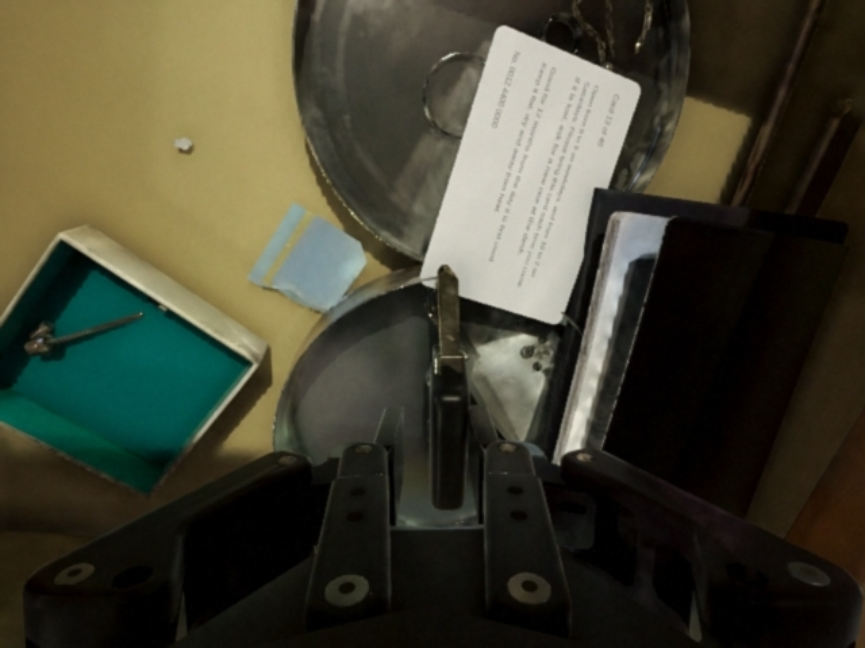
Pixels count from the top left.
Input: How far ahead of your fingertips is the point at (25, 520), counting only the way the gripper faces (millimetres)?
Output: 18 millimetres.
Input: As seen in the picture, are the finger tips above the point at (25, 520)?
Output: Yes.
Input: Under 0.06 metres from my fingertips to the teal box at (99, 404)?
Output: No.
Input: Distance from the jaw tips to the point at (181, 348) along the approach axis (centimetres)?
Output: 1.2 centimetres.
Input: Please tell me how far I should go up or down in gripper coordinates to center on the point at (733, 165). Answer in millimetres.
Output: Up by 97 millimetres.
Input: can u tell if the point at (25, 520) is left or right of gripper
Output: Left.
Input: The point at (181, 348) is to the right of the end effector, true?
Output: No.
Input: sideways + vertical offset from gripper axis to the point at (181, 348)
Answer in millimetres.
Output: Left by 94 millimetres; up by 28 millimetres.
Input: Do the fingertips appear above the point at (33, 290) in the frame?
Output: No.
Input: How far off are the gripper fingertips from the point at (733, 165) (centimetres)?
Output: 15.5 centimetres.
